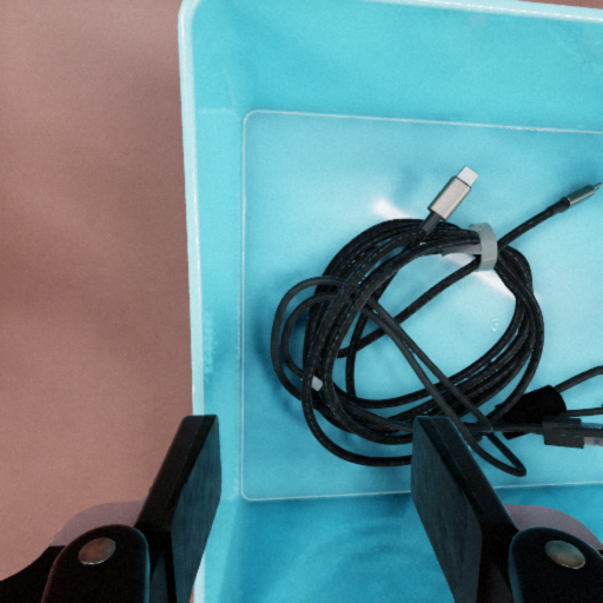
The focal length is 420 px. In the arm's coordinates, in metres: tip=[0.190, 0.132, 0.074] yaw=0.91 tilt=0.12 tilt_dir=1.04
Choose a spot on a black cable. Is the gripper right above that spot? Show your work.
Black cable: at (539, 413)
Spot straight below the gripper: (279, 317)
Error right in the image ≈ 0.150 m
Error up in the image ≈ -0.059 m
Image right, in the arm's axes = (cos(yaw), sin(yaw)) = (cos(0.91), sin(0.91)) = (0.614, 0.790)
Image up, in the arm's axes = (-sin(yaw), cos(yaw)) = (-0.790, 0.614)
Move = error right · image right + error up · image up = 0.150 · (0.614, 0.790) + (-0.059) · (-0.790, 0.614) = (0.139, 0.082) m
Target = tip + move = (0.190, 0.132) + (0.139, 0.082) = (0.329, 0.214) m
Distance to move = √(0.139² + 0.082²) = 0.161 m
Lined up (within 0.02 m)? 0.161 ≥ 0.02, so no
